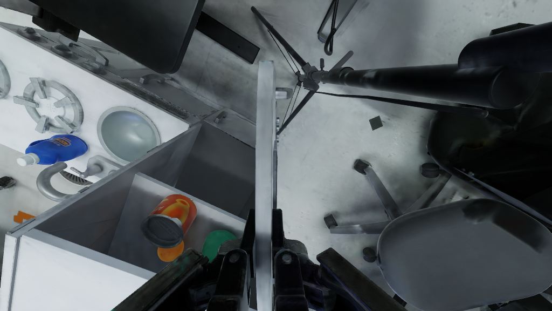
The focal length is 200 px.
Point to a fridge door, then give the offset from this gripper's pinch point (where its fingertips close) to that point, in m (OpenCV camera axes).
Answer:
[264,143], offset (0.001, -0.052, -0.035)

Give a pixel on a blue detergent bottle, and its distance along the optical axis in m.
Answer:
(55,147), 0.470 m

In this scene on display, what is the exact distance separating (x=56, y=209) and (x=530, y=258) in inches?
45.55

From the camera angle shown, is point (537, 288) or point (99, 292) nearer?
point (99, 292)

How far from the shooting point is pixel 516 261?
643 mm

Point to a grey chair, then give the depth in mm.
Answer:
(434, 244), 616 mm

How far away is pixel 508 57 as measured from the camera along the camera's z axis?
0.069 meters

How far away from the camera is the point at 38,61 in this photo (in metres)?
0.470

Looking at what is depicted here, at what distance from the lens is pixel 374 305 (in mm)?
73

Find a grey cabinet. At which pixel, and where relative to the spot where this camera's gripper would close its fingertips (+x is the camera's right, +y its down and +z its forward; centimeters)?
(228, 121), offset (-16.7, -17.0, 58.7)

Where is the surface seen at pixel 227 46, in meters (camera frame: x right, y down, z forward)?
(-0.199, -0.450, 0.827)

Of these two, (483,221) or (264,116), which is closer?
(264,116)

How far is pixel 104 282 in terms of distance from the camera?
19.6cm

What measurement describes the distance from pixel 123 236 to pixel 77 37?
34.0 cm

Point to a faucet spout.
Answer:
(46, 173)

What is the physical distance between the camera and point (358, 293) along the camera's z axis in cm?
7.7

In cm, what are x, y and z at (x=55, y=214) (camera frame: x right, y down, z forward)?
(-22.5, 6.0, 20.5)

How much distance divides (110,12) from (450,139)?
1.101m

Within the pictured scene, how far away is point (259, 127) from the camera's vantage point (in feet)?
0.355

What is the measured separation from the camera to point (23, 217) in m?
1.176

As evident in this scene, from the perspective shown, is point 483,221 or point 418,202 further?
point 418,202

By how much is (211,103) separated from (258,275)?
0.854 metres
